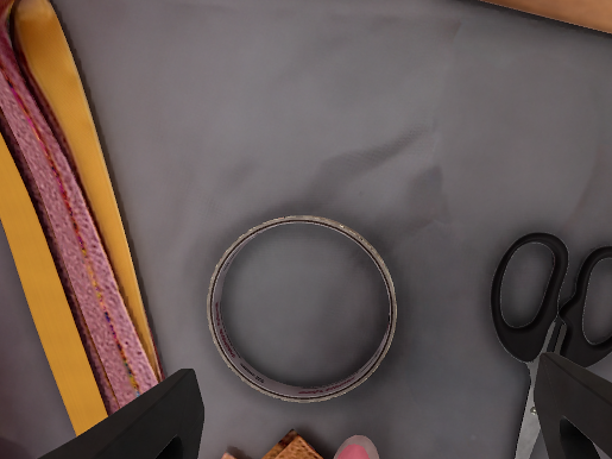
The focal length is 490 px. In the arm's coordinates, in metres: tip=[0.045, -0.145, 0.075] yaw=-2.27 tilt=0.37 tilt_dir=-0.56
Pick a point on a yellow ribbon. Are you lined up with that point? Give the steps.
Yellow ribbon: pixel (83, 151)
Going straight down, the gripper lands at: (376, 293)
Gap right in the picture: about -0.121 m
Gap up in the picture: about 0.067 m
Picture right, in the arm's axes = (cos(yaw), sin(yaw)) = (cos(-2.27), sin(-2.27)) = (-0.644, -0.765)
Picture up, in the arm's axes = (-sin(yaw), cos(yaw)) = (0.765, -0.644)
Move = gap right * picture right + gap up * picture up = -0.121 * (-0.644, -0.765) + 0.067 * (0.765, -0.644) = (0.129, 0.049) m
Target = tip + move = (0.045, -0.145) + (0.129, 0.049) = (0.174, -0.096) m
Distance to move = sqrt(0.129^2 + 0.049^2) = 0.138 m
Lined up (within 0.02 m)? 0.138 >= 0.02, so no
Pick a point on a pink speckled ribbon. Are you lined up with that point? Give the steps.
Pink speckled ribbon: pixel (84, 253)
Going straight down, the gripper lands at: (376, 293)
Gap right in the picture: about -0.124 m
Gap up in the picture: about 0.024 m
Picture right, in the arm's axes = (cos(yaw), sin(yaw)) = (cos(-2.27), sin(-2.27)) = (-0.644, -0.765)
Picture up, in the arm's axes = (-sin(yaw), cos(yaw)) = (0.765, -0.644)
Move = gap right * picture right + gap up * picture up = -0.124 * (-0.644, -0.765) + 0.024 * (0.765, -0.644) = (0.098, 0.079) m
Target = tip + move = (0.045, -0.145) + (0.098, 0.079) = (0.143, -0.066) m
Distance to move = sqrt(0.098^2 + 0.079^2) = 0.126 m
Lined up (within 0.02 m)? 0.126 >= 0.02, so no
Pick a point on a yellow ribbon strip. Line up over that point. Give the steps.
Yellow ribbon strip: pixel (61, 347)
Going straight down, the gripper lands at: (376, 293)
Gap right in the picture: about -0.139 m
Gap up in the picture: about -0.018 m
Picture right, in the arm's axes = (cos(yaw), sin(yaw)) = (cos(-2.27), sin(-2.27)) = (-0.644, -0.765)
Picture up, in the arm's axes = (-sin(yaw), cos(yaw)) = (0.765, -0.644)
Move = gap right * picture right + gap up * picture up = -0.139 * (-0.644, -0.765) + (-0.018) * (0.765, -0.644) = (0.076, 0.118) m
Target = tip + move = (0.045, -0.145) + (0.076, 0.118) = (0.121, -0.027) m
Distance to move = sqrt(0.076^2 + 0.118^2) = 0.140 m
Already lined up (within 0.02 m)? 0.140 >= 0.02, so no
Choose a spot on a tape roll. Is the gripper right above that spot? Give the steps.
Tape roll: pixel (214, 307)
Going straight down, the gripper lands at: (376, 293)
Gap right in the picture: about -0.070 m
Gap up in the picture: about -0.002 m
Picture right, in the arm's axes = (cos(yaw), sin(yaw)) = (cos(-2.27), sin(-2.27)) = (-0.644, -0.765)
Picture up, in the arm's axes = (-sin(yaw), cos(yaw)) = (0.765, -0.644)
Move = gap right * picture right + gap up * picture up = -0.070 * (-0.644, -0.765) + (-0.002) * (0.765, -0.644) = (0.044, 0.055) m
Target = tip + move = (0.045, -0.145) + (0.044, 0.055) = (0.089, -0.090) m
Distance to move = sqrt(0.044^2 + 0.055^2) = 0.070 m
Lined up (within 0.02 m)? 0.070 >= 0.02, so no
